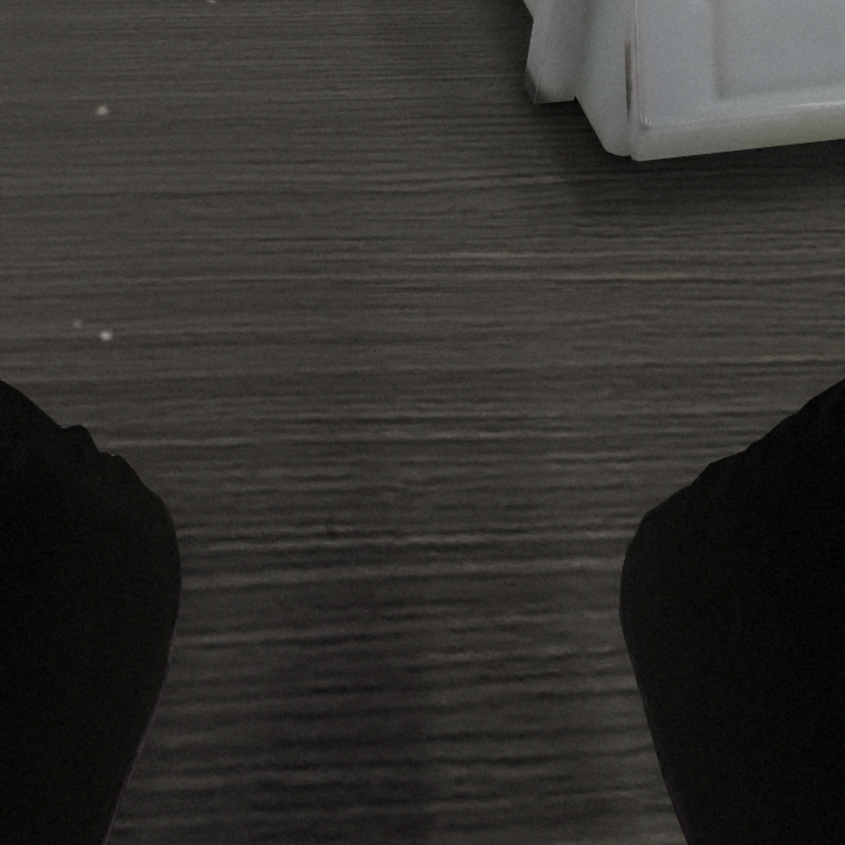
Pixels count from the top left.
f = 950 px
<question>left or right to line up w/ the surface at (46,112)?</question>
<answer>left</answer>
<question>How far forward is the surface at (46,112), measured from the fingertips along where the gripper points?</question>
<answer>5.8 in</answer>
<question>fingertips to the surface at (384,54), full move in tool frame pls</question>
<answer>left 0.1 in, up 1.1 in, forward 6.9 in</answer>
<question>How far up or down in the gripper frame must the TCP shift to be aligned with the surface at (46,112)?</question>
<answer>up 0.7 in</answer>
